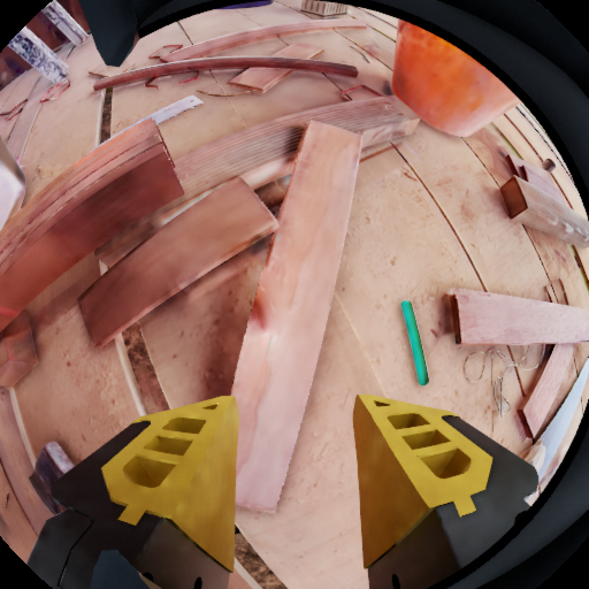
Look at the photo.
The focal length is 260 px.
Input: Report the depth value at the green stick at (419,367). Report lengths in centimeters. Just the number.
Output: 24
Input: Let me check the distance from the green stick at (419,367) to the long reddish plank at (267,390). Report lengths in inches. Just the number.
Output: 6
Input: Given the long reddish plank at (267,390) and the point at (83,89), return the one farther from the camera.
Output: point at (83,89)
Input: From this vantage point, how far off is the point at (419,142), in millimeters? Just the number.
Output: 341
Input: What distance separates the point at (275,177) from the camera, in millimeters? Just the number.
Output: 278
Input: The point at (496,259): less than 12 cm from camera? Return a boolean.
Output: False
